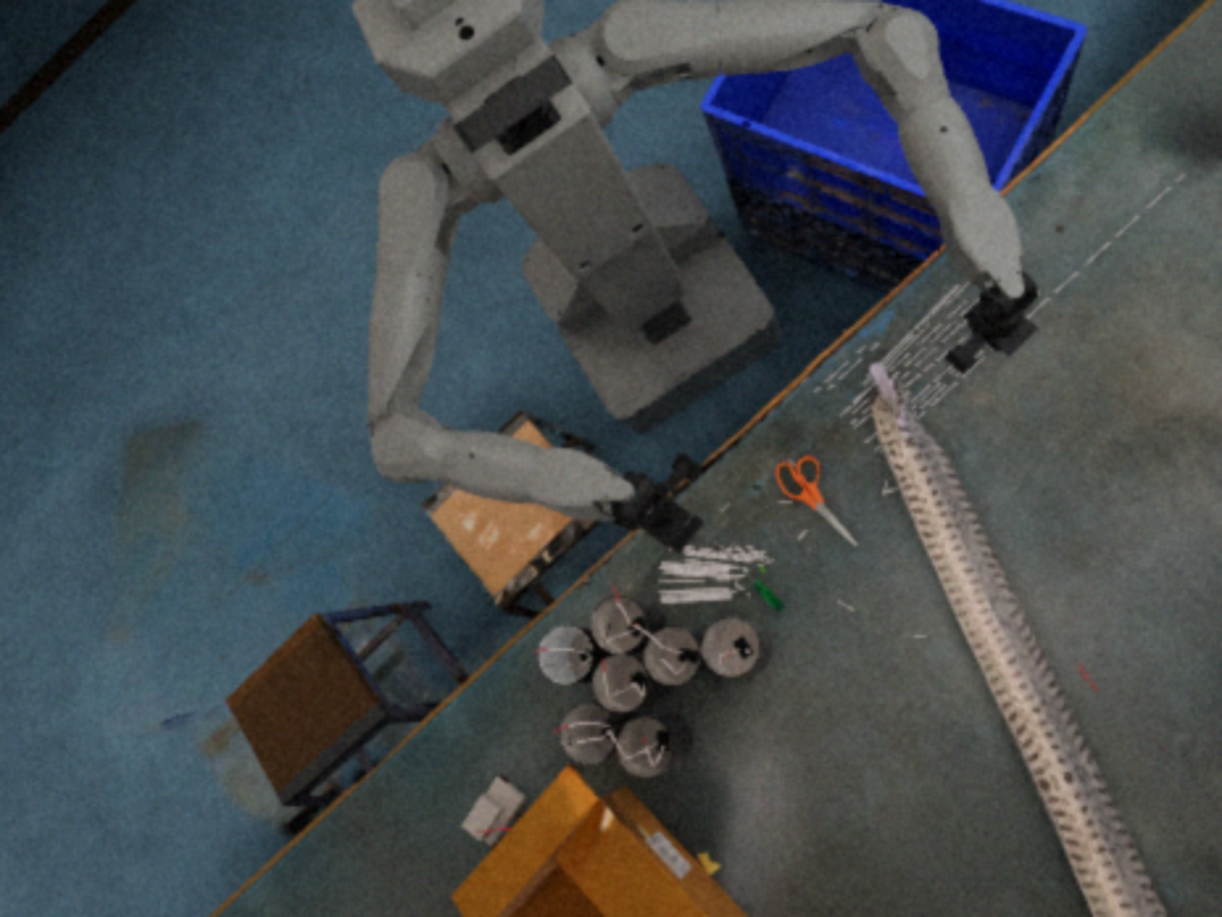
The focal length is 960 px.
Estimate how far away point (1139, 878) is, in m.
1.451
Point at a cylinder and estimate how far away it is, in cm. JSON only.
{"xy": [620, 615], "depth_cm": 175.7}
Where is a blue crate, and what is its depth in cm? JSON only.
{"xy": [862, 251], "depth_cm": 244.2}
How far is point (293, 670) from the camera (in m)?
2.175
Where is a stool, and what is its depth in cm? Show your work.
Pixel: (275, 710)
Edge pixels: (290, 635), (381, 731)
Apparent size = √((381 - 290)² + (731 - 635)²) = 132 px
Real size ≈ 30.7 cm
Distance from the camera = focal length · real size / apparent size = 960 · 30.7 / 132 = 223.3 cm
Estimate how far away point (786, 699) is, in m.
1.664
